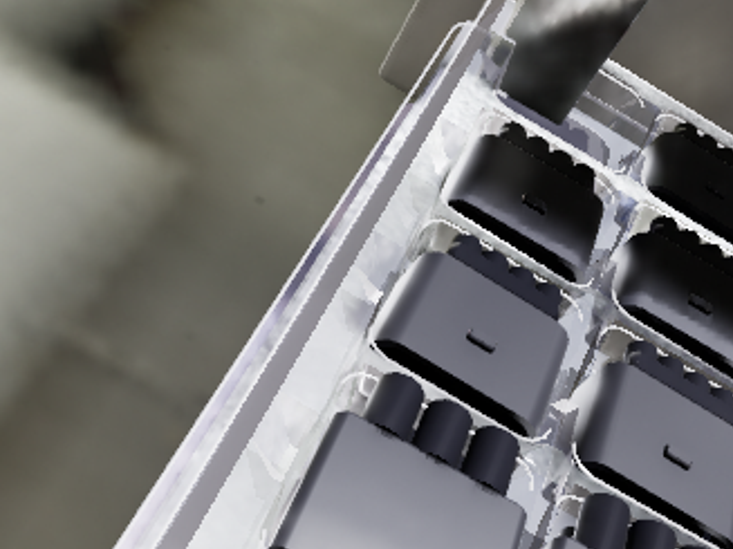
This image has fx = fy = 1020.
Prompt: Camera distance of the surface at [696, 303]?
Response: about 12.1in

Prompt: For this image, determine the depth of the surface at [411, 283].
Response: about 10.7in

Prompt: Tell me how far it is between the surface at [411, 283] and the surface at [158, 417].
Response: about 22.0in

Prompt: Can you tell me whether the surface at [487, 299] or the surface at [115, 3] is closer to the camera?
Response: the surface at [487, 299]

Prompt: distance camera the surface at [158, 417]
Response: about 31.2in

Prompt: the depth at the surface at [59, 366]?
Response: about 31.0in

